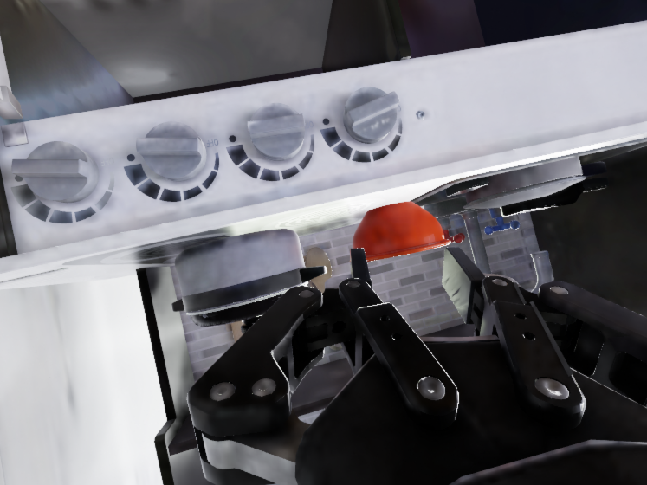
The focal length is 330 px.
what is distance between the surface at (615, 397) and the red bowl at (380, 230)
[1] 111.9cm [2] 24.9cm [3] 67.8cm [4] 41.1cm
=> 2
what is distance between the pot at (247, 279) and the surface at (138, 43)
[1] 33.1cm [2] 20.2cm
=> 1
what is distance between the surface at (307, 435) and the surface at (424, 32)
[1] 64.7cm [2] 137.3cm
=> 1
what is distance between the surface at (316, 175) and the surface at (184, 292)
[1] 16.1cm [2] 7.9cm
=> 1
